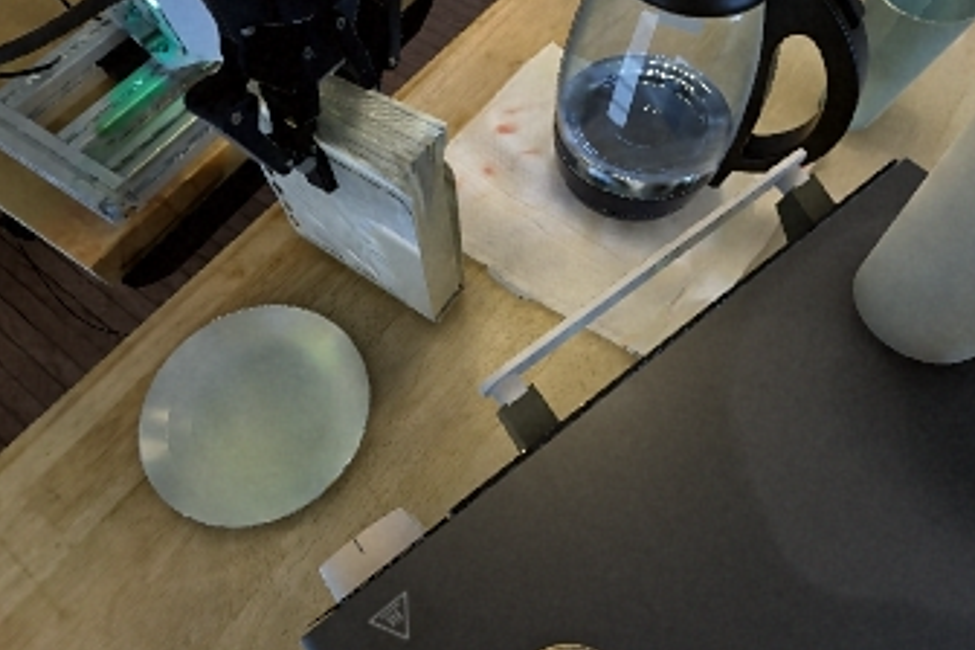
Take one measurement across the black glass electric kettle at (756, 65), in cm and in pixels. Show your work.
Real span: about 19.6 cm
Opposite edges: (568, 32), (864, 85)
Span in pixels = sqrt((864 - 568)^2 + (85 - 32)^2) = 301 px
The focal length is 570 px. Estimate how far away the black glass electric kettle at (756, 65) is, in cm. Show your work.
Depth = focal length * real span / span in pixels = 570 * 19.6 / 301 = 37.1 cm
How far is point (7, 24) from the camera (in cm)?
72.9
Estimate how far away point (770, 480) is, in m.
0.220
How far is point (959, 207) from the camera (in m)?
0.183
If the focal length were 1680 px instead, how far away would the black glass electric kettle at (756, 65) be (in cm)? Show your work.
Depth = focal length * real span / span in pixels = 1680 * 19.6 / 301 = 109.4 cm
